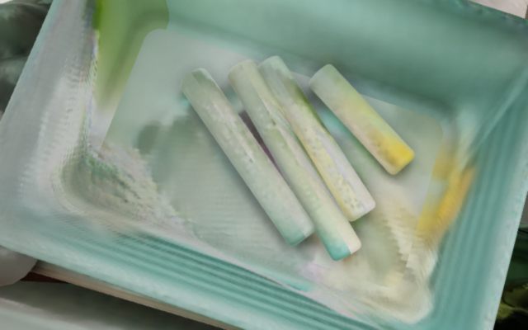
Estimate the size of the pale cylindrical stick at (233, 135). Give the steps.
Physical span ≈ 14.4 cm
Edge pixels: (189, 72), (304, 238)
Span in pixels = √((304 − 189)² + (238 − 72)²) = 202 px
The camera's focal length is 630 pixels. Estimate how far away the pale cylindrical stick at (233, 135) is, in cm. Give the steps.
Depth = focal length × physical span / span in pixels = 630 × 14.4 / 202 = 44.9 cm
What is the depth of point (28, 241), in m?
0.376
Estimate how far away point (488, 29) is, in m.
0.419
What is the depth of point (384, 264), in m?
0.459
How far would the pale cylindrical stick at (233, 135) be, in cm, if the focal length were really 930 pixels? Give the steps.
Depth = focal length × physical span / span in pixels = 930 × 14.4 / 202 = 66.3 cm
